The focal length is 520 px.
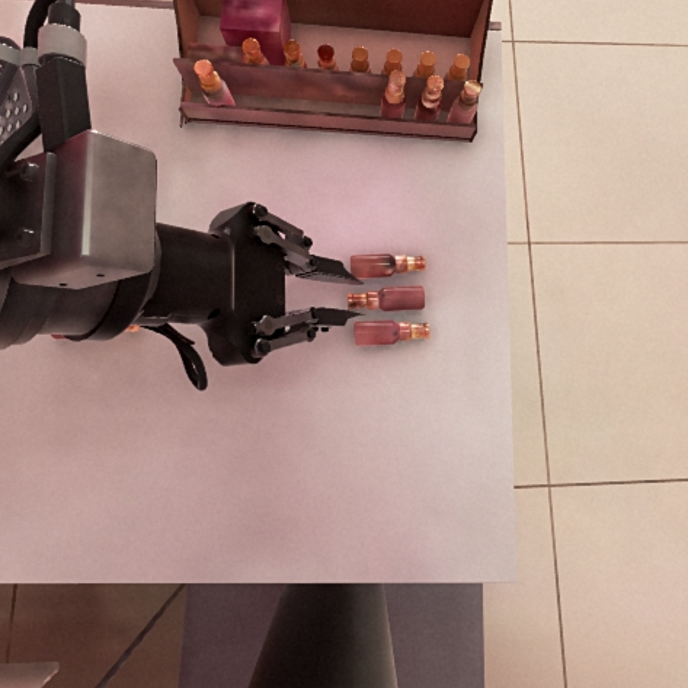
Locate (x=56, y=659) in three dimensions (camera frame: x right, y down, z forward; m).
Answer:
(-0.541, 0.587, 1.163)

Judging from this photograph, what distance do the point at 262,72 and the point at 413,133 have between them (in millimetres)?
128

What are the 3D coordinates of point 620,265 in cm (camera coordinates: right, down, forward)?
(66.3, -19.0, 117.9)

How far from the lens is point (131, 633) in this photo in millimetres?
1162

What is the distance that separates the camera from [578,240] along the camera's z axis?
1185mm

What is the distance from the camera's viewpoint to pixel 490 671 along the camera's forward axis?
114.0 centimetres

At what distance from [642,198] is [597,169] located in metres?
0.13

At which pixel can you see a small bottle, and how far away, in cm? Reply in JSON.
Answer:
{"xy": [399, 303], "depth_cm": 39.5}

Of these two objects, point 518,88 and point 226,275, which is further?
point 518,88

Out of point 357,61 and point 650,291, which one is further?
point 650,291

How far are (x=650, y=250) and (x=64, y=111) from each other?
1.32 metres

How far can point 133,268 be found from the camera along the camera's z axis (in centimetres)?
16.1

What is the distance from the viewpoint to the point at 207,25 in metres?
0.42

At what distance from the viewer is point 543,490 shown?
45.52 inches

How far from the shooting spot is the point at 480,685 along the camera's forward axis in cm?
89.2

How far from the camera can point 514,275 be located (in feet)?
3.88

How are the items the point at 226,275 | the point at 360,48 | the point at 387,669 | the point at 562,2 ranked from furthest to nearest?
the point at 562,2 > the point at 387,669 > the point at 360,48 > the point at 226,275

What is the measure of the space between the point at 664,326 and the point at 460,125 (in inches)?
40.51
